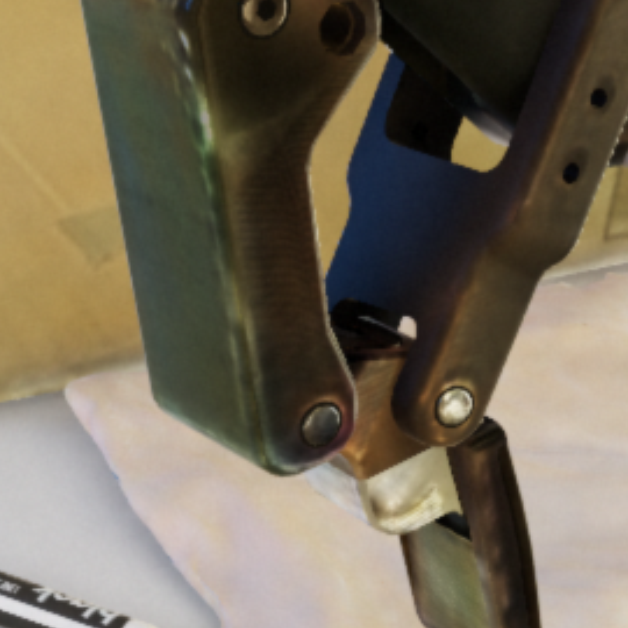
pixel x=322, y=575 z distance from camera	0.665 m
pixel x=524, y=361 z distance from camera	0.850 m
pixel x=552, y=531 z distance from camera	0.726 m
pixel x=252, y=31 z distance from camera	0.192 m
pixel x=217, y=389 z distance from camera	0.209 m
